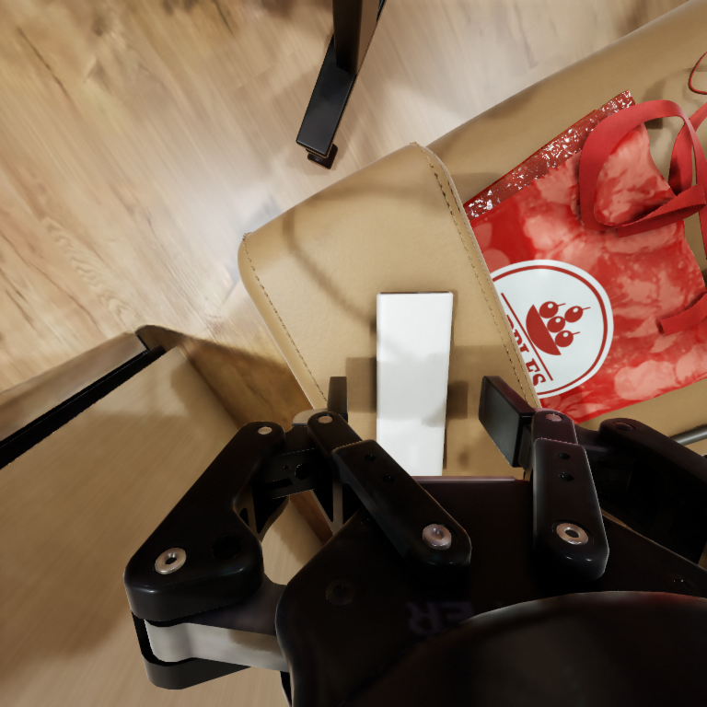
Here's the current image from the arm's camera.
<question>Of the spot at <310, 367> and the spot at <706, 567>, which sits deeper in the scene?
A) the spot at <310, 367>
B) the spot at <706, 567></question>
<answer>A</answer>
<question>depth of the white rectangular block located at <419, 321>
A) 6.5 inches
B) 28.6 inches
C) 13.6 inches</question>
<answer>A</answer>
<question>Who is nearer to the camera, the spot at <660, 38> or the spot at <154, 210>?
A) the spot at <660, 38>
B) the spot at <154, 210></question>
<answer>A</answer>
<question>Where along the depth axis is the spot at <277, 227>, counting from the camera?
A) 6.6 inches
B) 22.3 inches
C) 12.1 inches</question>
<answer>A</answer>
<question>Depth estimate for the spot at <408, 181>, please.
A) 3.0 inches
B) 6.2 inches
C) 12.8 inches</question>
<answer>B</answer>
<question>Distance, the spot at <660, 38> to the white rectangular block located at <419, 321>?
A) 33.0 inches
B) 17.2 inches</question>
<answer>B</answer>
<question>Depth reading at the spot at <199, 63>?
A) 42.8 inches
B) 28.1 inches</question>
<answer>B</answer>
